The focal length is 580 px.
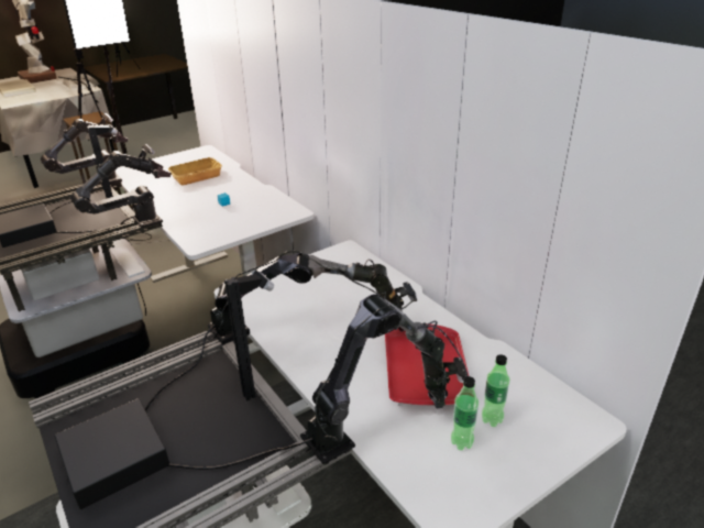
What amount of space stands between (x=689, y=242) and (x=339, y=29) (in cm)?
146.1

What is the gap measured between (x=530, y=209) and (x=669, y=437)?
5.069 feet

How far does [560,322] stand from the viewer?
1.79 metres

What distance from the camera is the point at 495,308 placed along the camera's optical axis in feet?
6.61

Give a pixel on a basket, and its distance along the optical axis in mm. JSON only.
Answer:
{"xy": [199, 173], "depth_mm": 3204}

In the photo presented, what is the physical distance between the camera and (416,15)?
1871mm

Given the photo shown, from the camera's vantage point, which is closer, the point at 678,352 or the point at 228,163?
the point at 678,352

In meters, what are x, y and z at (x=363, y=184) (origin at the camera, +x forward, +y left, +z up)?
(2.433, -0.048, 0.335)

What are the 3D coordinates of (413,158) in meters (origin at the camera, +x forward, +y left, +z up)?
(2.116, -0.222, 0.383)

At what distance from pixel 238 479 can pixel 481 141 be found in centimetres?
121.9

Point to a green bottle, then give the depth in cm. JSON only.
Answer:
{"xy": [463, 419], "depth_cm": 156.5}

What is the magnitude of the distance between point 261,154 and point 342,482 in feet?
5.78

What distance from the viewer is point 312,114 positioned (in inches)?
101.97

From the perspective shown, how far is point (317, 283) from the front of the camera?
236.4 centimetres

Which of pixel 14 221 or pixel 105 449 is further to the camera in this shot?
pixel 14 221

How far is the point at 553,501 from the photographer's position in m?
2.08

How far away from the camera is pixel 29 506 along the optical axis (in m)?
2.34

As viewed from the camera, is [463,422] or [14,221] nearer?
[463,422]

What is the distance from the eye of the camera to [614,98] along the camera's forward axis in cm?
142.5
